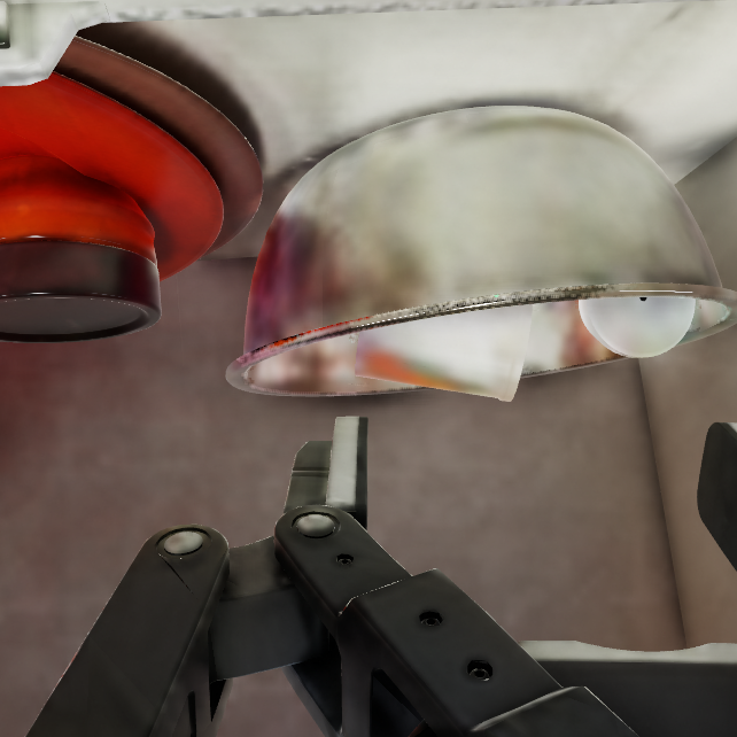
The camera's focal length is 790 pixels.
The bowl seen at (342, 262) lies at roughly 0.225 metres from the camera.
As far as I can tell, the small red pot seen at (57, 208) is 0.228 metres from the camera.
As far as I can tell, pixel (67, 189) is 0.231 metres from the camera.
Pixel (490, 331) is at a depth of 0.234 metres.
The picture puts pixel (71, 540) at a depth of 0.355 metres.
